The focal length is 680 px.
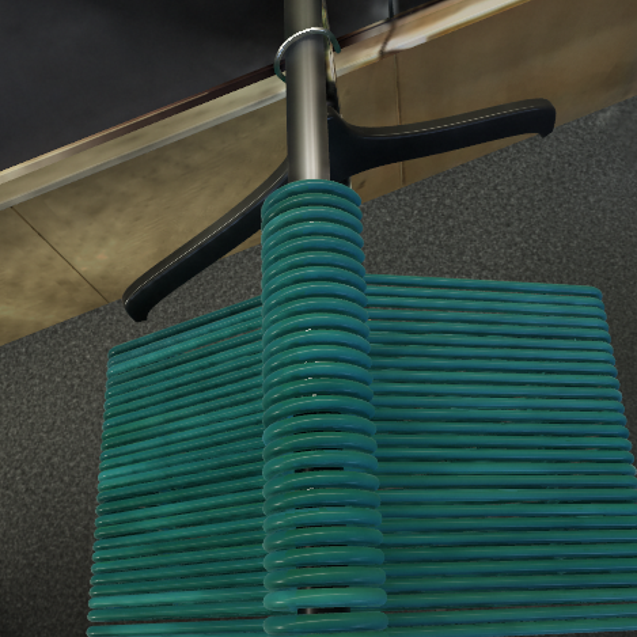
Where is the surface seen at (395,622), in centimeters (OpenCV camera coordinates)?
(4.7, 18.4, 39.8)

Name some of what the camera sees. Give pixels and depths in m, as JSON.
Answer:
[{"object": "black hanger", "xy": [387, 147], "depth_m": 0.559}]

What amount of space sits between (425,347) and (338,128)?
176mm

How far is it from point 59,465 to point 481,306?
1.867m

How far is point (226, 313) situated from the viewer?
0.529 m

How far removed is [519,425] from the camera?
0.473m

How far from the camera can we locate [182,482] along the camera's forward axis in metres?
0.493

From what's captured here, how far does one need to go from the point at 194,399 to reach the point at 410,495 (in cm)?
18.2

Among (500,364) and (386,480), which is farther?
(500,364)

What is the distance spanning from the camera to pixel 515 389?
0.484 m

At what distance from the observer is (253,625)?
0.422 metres

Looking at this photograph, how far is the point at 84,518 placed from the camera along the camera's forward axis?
1986 mm

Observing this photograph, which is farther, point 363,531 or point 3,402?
point 3,402

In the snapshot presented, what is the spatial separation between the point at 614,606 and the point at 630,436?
1.571 m

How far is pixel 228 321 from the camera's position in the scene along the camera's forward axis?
524mm

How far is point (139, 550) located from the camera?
49.3cm

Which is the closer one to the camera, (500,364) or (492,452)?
(492,452)

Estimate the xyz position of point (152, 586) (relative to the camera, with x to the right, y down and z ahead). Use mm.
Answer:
(-119, 192, 475)
